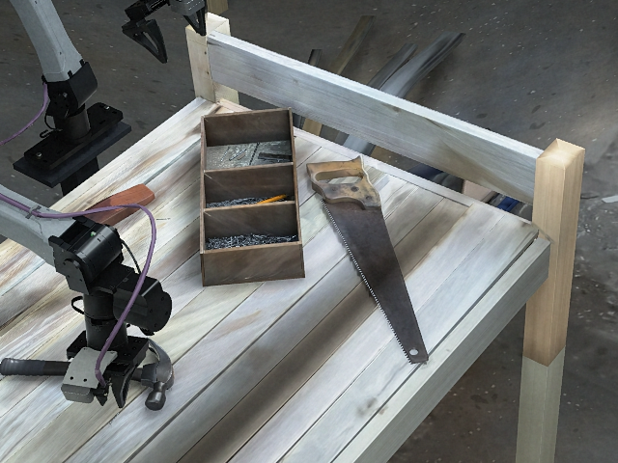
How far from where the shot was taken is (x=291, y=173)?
7.217ft

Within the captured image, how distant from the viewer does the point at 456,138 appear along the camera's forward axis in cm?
211.8

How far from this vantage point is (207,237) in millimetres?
2144

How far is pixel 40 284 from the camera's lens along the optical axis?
2.106m

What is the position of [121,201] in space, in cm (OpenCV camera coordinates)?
(-32.8, -5.3, 222.6)

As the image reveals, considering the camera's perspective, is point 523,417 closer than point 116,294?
No

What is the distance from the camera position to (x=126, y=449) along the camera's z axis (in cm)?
182.8

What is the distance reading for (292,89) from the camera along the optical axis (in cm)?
230.2

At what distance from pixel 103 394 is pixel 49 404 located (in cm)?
20.0

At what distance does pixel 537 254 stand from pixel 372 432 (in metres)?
0.461

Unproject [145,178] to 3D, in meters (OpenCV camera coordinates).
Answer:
(-0.295, -0.095, 2.303)

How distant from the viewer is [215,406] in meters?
1.879

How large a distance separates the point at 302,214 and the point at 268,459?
53.6 centimetres

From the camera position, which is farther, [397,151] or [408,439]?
[408,439]

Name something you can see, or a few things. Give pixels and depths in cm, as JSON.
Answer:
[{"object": "hand saw", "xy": [385, 283], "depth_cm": 204.4}, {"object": "brown wooden compartmented box", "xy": [270, 177], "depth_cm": 220.2}]

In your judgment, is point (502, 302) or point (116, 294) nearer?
point (116, 294)

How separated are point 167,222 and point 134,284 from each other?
50.2 centimetres

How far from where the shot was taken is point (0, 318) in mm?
2049
